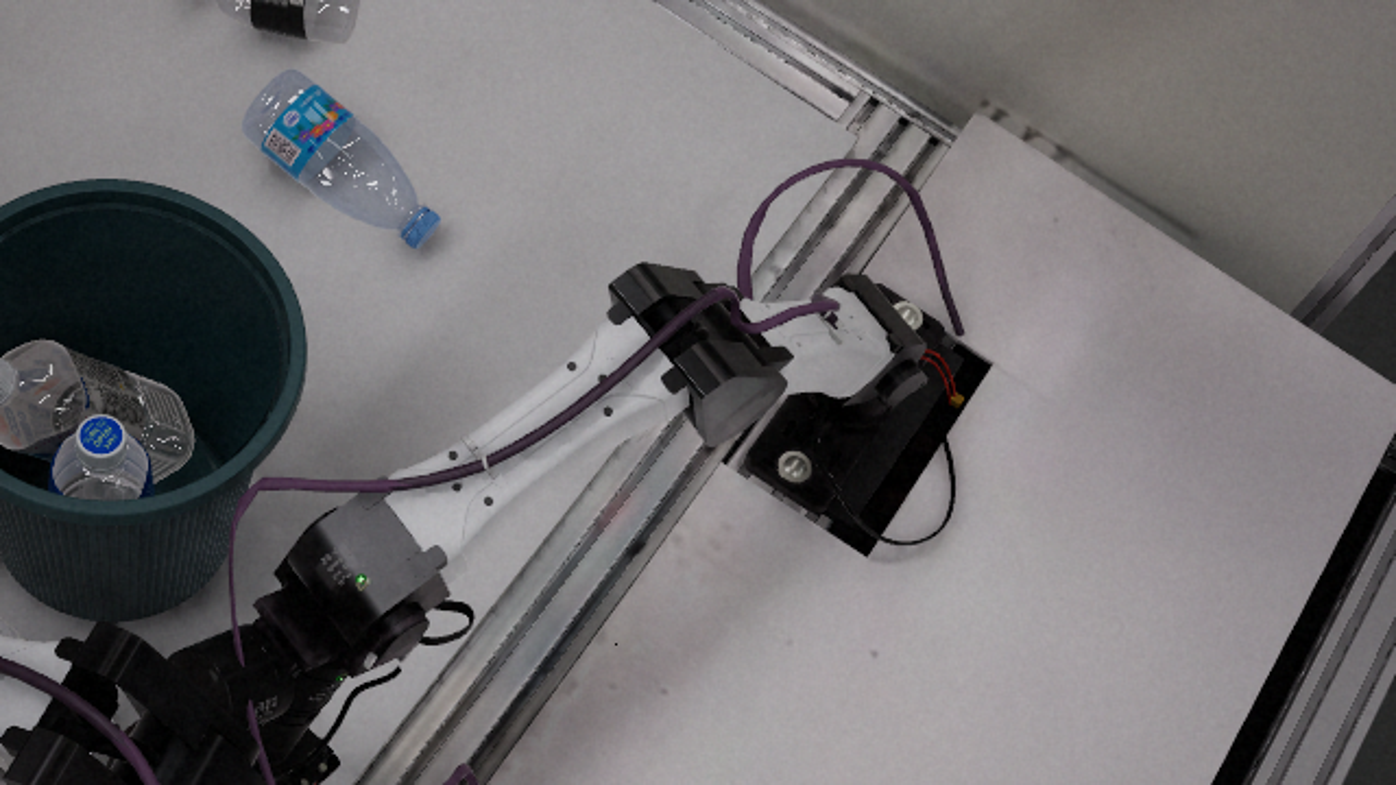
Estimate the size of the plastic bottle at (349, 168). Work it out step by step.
Physical span ≈ 14.9 cm
Edge pixels: (259, 93), (416, 223)
Apparent span = sqrt((416 - 259)^2 + (223 - 93)^2) = 204 px
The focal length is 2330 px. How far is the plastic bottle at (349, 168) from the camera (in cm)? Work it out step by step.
Depth = focal length * physical span / apparent span = 2330 * 14.9 / 204 = 170.2 cm
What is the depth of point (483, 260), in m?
1.776
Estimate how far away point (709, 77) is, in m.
1.901
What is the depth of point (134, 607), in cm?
155.8
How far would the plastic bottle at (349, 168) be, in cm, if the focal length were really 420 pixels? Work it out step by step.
Depth = focal length * physical span / apparent span = 420 * 14.9 / 204 = 30.7 cm
